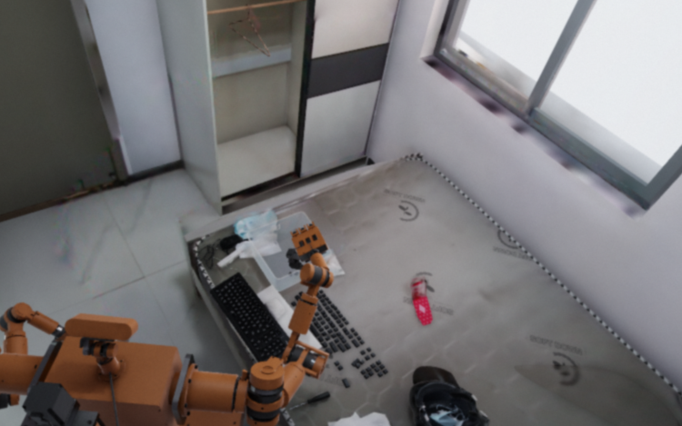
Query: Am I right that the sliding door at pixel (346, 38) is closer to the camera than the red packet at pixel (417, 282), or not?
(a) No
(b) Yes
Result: (a) No
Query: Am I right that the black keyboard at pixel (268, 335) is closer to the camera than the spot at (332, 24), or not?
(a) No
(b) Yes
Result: (b) Yes
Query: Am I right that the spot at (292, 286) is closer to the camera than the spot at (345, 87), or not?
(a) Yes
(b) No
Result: (a) Yes
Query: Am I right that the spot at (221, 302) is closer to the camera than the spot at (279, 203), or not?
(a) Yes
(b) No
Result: (a) Yes
